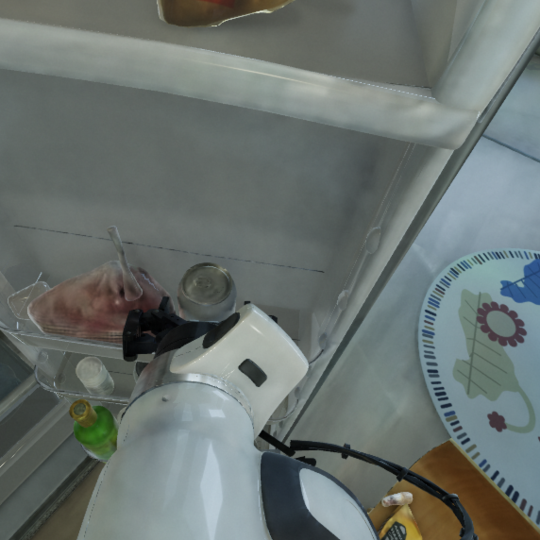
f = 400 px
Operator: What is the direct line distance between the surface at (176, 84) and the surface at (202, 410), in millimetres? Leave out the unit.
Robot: 171
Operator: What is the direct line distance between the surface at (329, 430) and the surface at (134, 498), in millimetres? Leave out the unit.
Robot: 1490
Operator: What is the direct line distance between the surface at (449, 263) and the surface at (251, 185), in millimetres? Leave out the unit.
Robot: 1975
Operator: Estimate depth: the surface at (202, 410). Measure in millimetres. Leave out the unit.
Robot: 229
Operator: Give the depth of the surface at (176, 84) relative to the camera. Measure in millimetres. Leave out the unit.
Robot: 179
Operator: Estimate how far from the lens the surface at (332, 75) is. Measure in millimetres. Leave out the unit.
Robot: 181
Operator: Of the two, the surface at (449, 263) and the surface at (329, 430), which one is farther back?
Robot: surface at (449, 263)
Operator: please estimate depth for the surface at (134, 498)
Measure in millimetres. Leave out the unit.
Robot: 168
